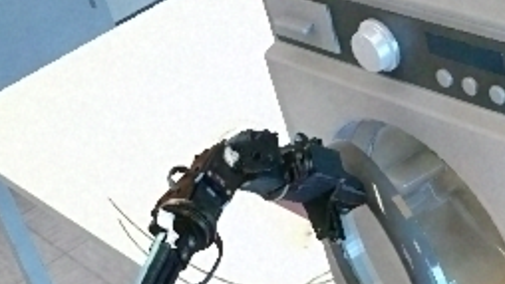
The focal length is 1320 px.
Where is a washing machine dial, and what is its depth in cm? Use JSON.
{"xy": [364, 44], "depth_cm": 116.2}
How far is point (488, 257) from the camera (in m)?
1.409
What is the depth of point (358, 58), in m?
1.183
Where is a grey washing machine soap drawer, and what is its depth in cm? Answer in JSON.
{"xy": [287, 22], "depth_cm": 126.1}
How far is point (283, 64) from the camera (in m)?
1.313
